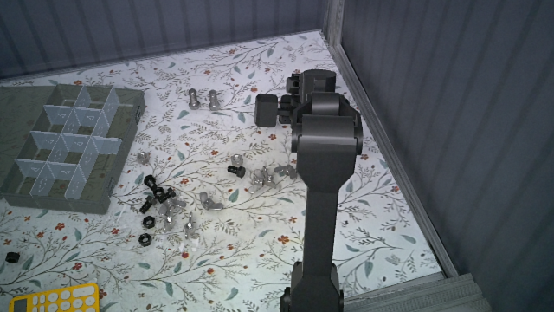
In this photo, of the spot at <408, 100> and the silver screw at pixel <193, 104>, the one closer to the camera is the spot at <408, 100>.
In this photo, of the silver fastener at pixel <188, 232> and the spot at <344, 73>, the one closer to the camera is the silver fastener at pixel <188, 232>.
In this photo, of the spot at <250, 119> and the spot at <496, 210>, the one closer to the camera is the spot at <496, 210>.
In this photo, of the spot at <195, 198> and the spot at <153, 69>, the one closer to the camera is the spot at <195, 198>.
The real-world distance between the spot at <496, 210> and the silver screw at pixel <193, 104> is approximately 0.667 metres.
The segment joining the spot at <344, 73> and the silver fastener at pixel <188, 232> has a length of 0.607 metres.
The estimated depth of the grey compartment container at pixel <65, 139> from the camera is 1.054 metres.
